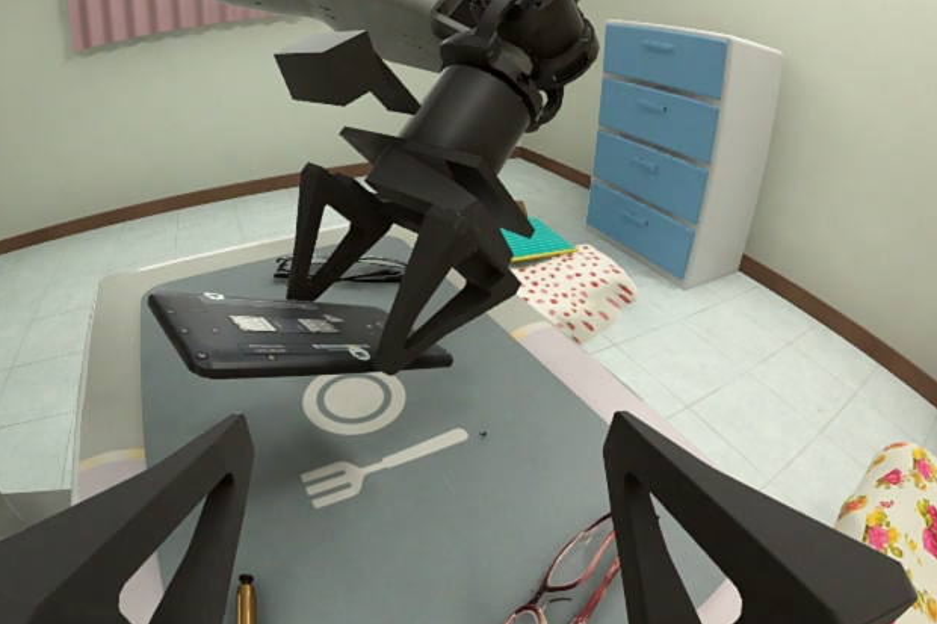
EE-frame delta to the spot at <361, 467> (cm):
left 3.7; down 14.8; forward 11.8
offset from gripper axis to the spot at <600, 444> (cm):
right 11.8; down 14.5
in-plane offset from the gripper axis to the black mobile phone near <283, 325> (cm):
left 6.6; down 3.7
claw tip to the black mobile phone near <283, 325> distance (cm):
13.0
